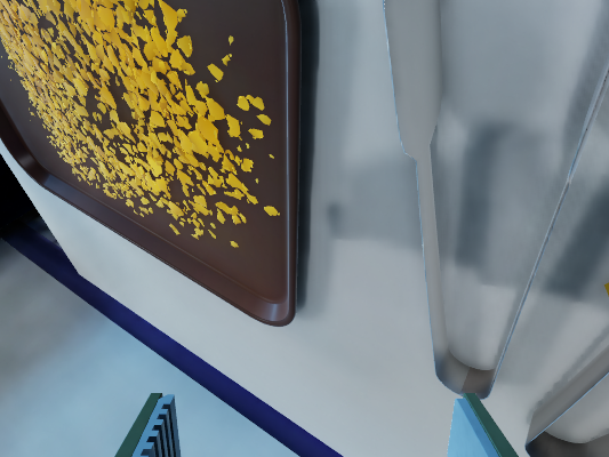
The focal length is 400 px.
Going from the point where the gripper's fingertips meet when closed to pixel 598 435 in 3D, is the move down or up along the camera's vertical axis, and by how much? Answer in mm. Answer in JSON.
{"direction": "down", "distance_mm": 59}

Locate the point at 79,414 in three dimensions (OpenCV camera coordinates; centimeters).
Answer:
(-33.8, 27.9, 59.5)

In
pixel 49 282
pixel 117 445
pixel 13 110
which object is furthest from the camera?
pixel 49 282

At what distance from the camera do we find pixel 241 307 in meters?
0.361

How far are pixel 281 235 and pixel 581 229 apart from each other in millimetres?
174

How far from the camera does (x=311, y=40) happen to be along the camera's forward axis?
7.19 inches

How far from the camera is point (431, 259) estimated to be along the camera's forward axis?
0.651 feet

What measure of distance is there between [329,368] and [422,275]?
18.7 centimetres

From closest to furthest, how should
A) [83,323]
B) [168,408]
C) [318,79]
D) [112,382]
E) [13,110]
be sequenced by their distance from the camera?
[168,408] → [318,79] → [13,110] → [112,382] → [83,323]

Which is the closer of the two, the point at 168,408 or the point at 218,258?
the point at 168,408

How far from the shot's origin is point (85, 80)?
0.993 ft

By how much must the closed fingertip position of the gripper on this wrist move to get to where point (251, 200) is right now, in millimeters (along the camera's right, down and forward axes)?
(-39, -81, 149)

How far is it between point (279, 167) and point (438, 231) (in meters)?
0.097

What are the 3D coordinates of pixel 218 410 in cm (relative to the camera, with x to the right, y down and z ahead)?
(-12.9, 27.4, 59.8)

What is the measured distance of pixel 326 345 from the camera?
1.176 feet

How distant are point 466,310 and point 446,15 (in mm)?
157

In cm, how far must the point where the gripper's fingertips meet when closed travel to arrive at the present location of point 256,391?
47.5

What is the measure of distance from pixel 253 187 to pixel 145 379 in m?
0.503

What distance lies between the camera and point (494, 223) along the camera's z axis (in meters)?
0.188

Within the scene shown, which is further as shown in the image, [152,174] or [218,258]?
[218,258]

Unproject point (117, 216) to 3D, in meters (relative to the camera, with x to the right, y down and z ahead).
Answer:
(-0.202, -0.013, 0.427)

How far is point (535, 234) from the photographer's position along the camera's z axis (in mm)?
180

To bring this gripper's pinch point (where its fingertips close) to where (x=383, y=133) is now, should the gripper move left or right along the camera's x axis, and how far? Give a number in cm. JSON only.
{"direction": "right", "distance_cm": 3.5}

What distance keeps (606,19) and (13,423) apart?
2.568 feet

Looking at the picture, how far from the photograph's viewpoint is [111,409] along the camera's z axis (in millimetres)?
600

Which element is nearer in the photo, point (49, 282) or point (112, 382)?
point (112, 382)

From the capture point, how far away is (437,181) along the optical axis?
191 millimetres
